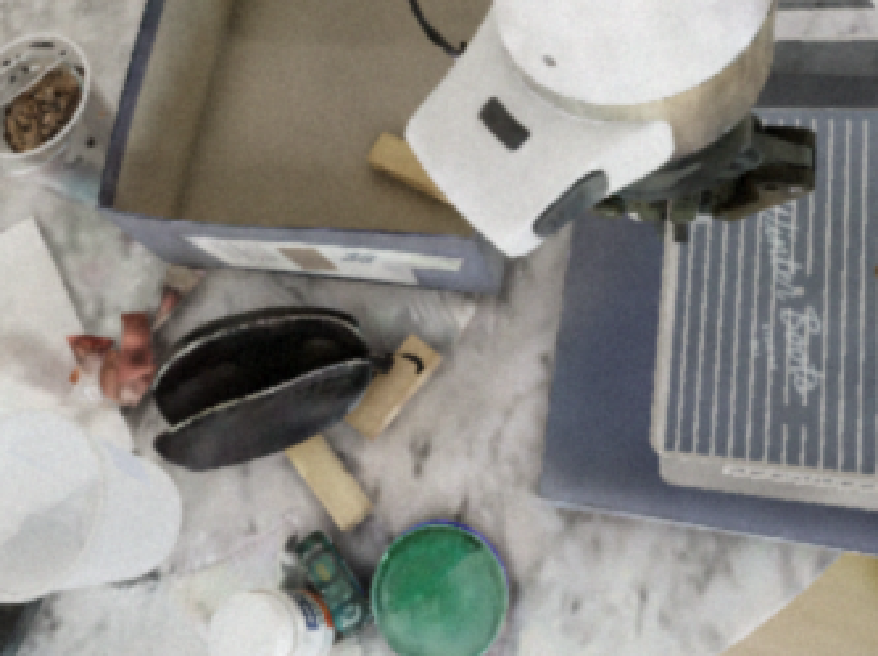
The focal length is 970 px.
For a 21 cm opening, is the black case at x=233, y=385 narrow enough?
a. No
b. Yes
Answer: b. Yes
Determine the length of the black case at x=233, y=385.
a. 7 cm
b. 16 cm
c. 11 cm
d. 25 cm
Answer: b. 16 cm
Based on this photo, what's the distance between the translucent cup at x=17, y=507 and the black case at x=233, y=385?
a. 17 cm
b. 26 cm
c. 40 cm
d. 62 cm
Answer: a. 17 cm
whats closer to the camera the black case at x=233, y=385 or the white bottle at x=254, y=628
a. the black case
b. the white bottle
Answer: b. the white bottle
